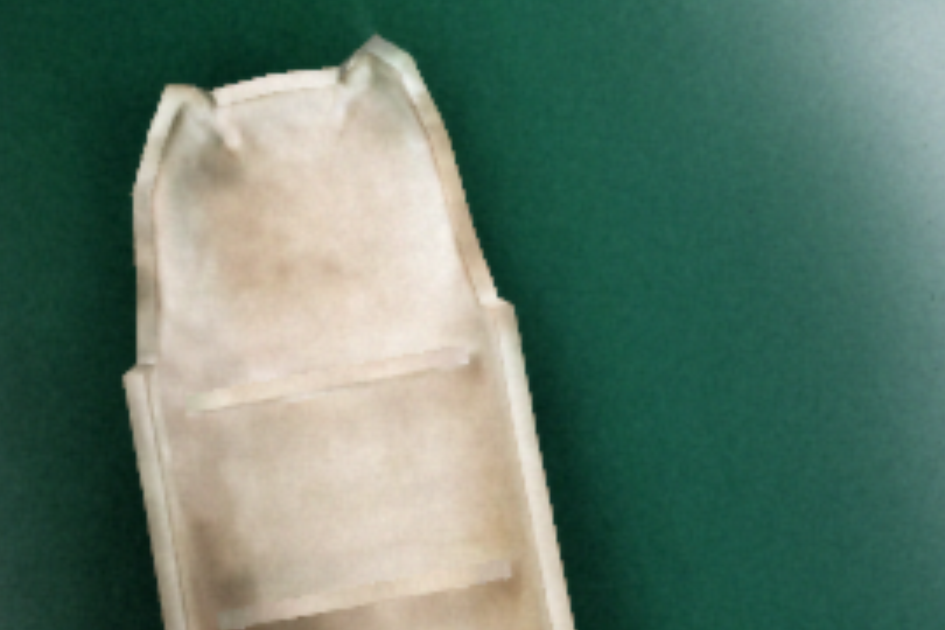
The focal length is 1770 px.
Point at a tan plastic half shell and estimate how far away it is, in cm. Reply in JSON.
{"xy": [400, 355], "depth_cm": 14.6}
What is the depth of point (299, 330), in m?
0.15
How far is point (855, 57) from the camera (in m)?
0.16
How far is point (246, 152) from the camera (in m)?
0.15
